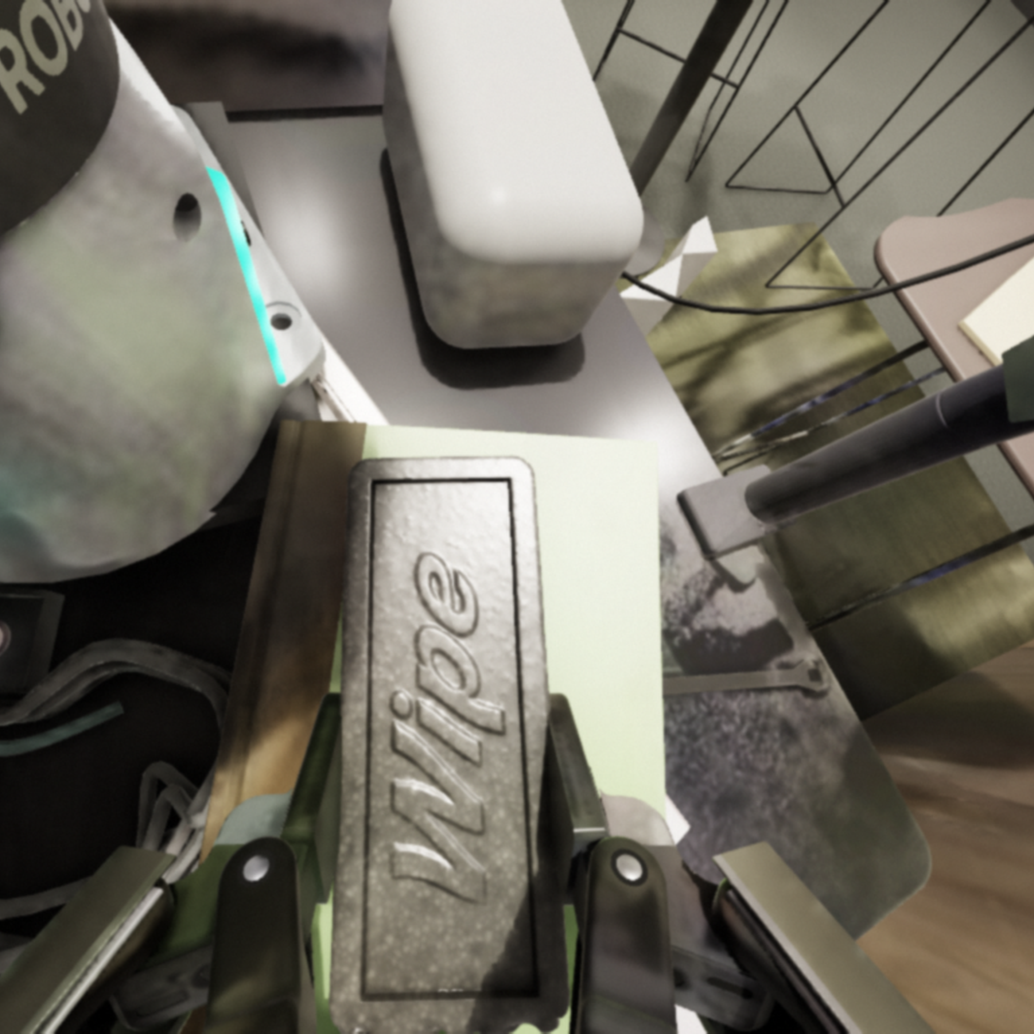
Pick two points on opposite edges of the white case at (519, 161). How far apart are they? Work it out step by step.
Physical size ≈ 11.9 cm
Opposite edges: (397, 189), (616, 140)
Size in pixels = √((616 − 397)² + (189 − 140)²) = 224 px
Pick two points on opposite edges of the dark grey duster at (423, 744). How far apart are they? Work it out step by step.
Physical size ≈ 4.7 cm
Opposite edges: (341, 744), (547, 744)
Size in pixels = 547 − 341 = 206 px
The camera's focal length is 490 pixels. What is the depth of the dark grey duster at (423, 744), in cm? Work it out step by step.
Depth = focal length × physical size ÷ size in pixels = 490 × 4.7 ÷ 206 = 11.2 cm
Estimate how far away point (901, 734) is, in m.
1.062
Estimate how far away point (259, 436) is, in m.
0.183
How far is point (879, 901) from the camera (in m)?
0.238
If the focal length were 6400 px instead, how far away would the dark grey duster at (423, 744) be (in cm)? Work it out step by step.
Depth = focal length × physical size ÷ size in pixels = 6400 × 4.7 ÷ 206 = 146.0 cm
